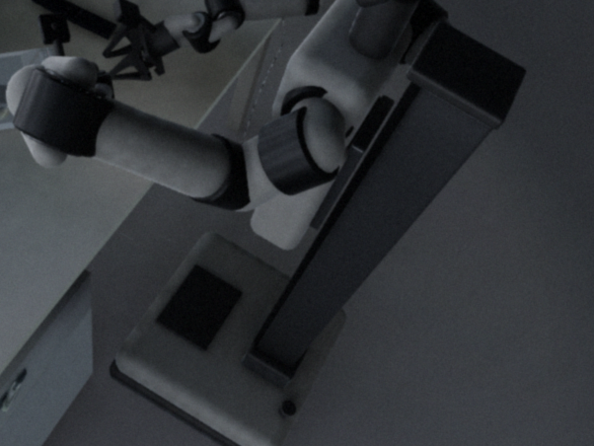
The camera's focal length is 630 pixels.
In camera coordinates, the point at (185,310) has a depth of 162 cm.
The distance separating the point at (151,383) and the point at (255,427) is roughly 28 cm.
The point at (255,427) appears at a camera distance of 152 cm.
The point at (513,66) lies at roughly 81 cm from the camera.
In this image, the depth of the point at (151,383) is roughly 152 cm.
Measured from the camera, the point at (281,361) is 153 cm away.
